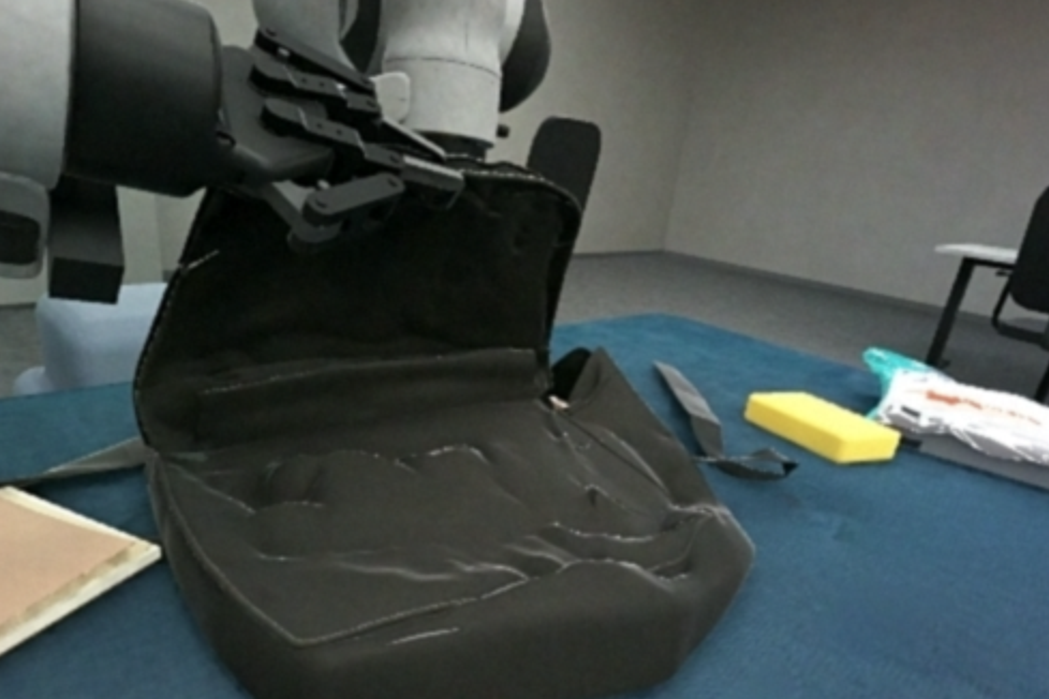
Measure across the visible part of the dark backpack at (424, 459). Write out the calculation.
Real span ≈ 33.5 cm
Opposite edges: (178, 262), (682, 665)
Apparent span = √((682 - 178)² + (665 - 262)²) = 645 px
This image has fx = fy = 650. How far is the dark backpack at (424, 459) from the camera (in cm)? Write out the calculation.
Depth = focal length · real span / apparent span = 650 · 33.5 / 645 = 33.8 cm
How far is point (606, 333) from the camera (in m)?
0.905
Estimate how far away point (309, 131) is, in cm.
27.6
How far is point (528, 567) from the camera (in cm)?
31.9
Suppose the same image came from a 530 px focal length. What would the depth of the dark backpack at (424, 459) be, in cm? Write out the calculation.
Depth = focal length · real span / apparent span = 530 · 33.5 / 645 = 27.5 cm
